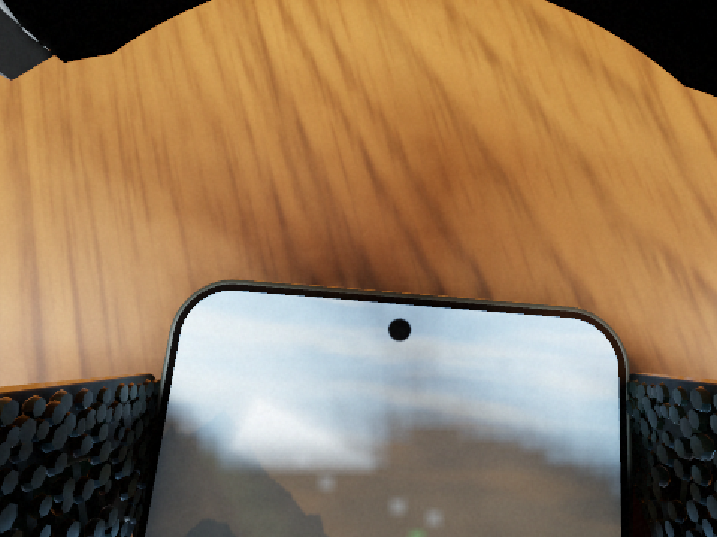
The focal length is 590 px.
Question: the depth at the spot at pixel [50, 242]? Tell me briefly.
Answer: Around 11.9 centimeters.

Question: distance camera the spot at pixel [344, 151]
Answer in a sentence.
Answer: It's about 11.8 centimeters away.

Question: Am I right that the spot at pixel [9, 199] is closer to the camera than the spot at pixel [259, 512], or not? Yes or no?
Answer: no

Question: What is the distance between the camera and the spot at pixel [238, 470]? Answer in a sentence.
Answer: Its depth is about 9.2 centimeters.

